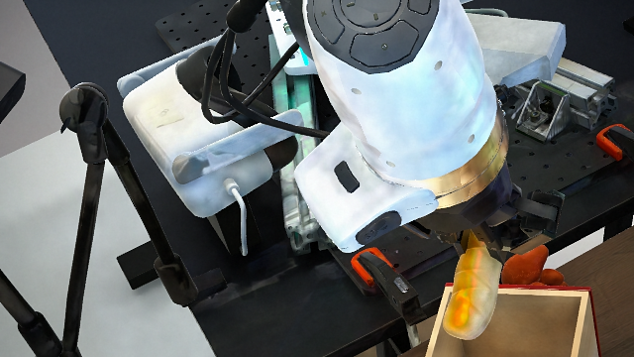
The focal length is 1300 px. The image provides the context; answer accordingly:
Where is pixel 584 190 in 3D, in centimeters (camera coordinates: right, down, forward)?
(24.9, 1.2, 120.8)

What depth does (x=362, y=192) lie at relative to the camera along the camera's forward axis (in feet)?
2.55

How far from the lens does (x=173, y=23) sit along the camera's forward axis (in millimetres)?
1607

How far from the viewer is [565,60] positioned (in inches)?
50.50

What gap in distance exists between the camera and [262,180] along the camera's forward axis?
1.19 metres

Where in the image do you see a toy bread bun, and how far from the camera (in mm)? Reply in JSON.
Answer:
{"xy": [477, 269], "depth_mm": 944}

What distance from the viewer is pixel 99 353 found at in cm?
229.6

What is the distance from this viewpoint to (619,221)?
129.0 centimetres

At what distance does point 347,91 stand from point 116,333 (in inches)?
67.87

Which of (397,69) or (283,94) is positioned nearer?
(397,69)

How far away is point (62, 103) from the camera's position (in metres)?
1.04

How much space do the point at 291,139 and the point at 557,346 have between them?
313 mm

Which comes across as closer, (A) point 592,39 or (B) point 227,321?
(B) point 227,321

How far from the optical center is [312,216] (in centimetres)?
119.5

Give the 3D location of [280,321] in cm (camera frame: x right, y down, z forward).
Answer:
(-3.3, 12.9, 117.3)

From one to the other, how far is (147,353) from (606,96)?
1231mm

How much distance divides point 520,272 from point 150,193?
44.3 cm

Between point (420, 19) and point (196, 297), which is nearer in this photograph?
point (420, 19)
